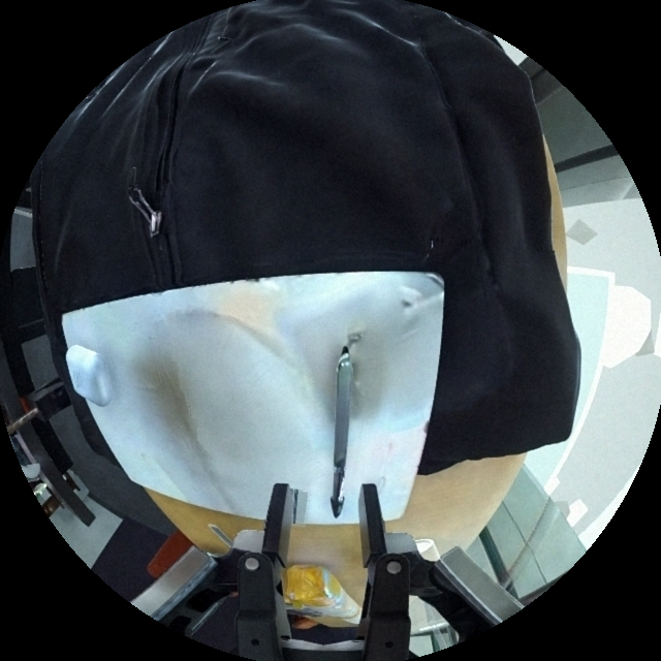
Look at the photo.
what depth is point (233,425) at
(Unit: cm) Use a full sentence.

The distance between the camera and point (233,425) comes out to 12.3 cm.

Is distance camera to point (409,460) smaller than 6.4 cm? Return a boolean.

false

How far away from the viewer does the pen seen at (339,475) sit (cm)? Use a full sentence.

The picture puts the pen seen at (339,475) at a depth of 12.3 cm.

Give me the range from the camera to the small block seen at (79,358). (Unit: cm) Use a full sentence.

From the lens, the small block seen at (79,358) is about 9.7 cm away.

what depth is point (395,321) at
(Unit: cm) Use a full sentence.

The depth of point (395,321) is 10.4 cm.

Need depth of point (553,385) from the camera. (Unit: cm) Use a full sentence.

From the lens, point (553,385) is about 8.2 cm away.

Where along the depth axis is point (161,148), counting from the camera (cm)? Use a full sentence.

The distance between the camera and point (161,148) comes out to 8.4 cm.

